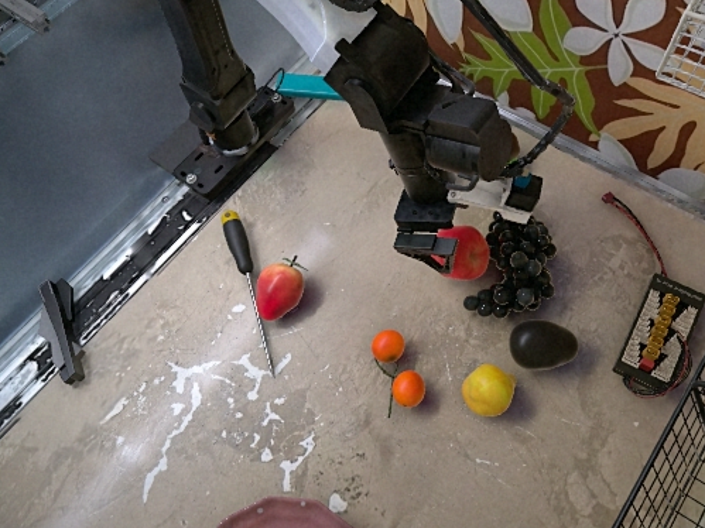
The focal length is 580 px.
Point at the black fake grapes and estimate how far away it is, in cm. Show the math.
Pixel: (526, 256)
Edges: (501, 319), (535, 219)
Span in the image = √((535 - 501)² + (319 - 219)²) = 106 px
Real span ≈ 13.9 cm
Depth = focal length × real span / span in the image = 580 × 13.9 / 106 = 76.1 cm
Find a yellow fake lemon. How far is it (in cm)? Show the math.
Pixel: (492, 401)
Edges: (475, 413), (500, 368)
Span in the image = √((500 - 475)² + (413 - 368)²) = 51 px
Real span ≈ 5.9 cm
Depth = focal length × real span / span in the image = 580 × 5.9 / 51 = 67.1 cm
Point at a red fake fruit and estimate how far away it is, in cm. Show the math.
Pixel: (270, 301)
Edges: (265, 267), (293, 307)
Span in the image = √((293 - 265)² + (307 - 267)²) = 49 px
Real span ≈ 6.1 cm
Depth = focal length × real span / span in the image = 580 × 6.1 / 49 = 72.2 cm
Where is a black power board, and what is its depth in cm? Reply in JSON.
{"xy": [656, 314], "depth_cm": 69.8}
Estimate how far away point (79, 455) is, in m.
0.689
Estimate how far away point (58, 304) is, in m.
0.754
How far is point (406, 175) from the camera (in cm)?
59.1
